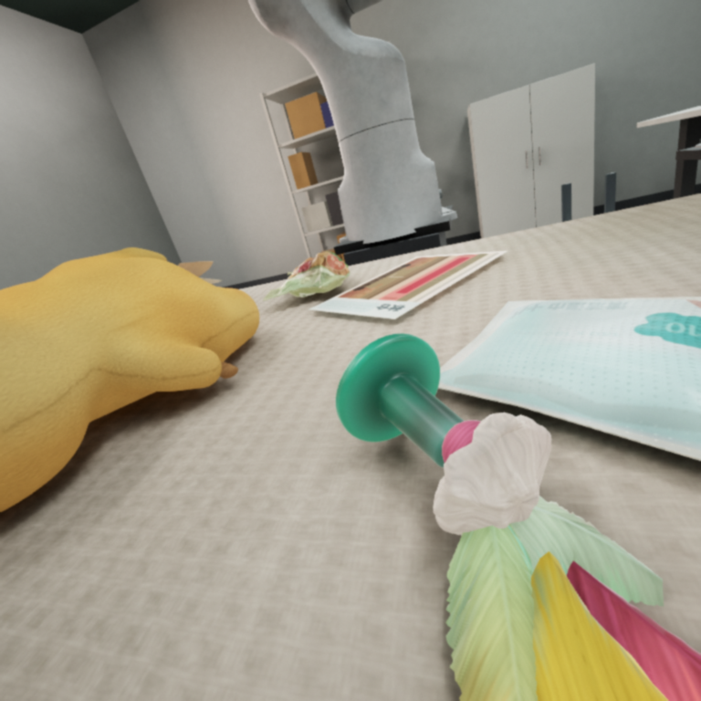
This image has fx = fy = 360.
what's the real distance the point at [38, 699] to the point at [266, 323]
Reply in plain English.
Answer: The 3D distance between the point at [38, 699] and the point at [266, 323] comes to 23.8 centimeters.
how about the point at [266, 323], is it farther than 49 centimeters from the camera
Answer yes or no.
Answer: no
Distance, the yellow feather shuttlecock toy @ [551, 564] to the point at [617, 424]? Reply in plain English.
Answer: The yellow feather shuttlecock toy @ [551, 564] and the point at [617, 424] sit about 5.0 centimeters from each other.
What is the depth value of the yellow plush toy @ [66, 365]? Reply in plain English.
Answer: The yellow plush toy @ [66, 365] lies at roughly 14.2 centimeters from the camera.
Looking at this photo, is the yellow feather shuttlecock toy @ [551, 564] farther from the camera than the card @ [391, 302]? Answer yes or no.
Answer: no
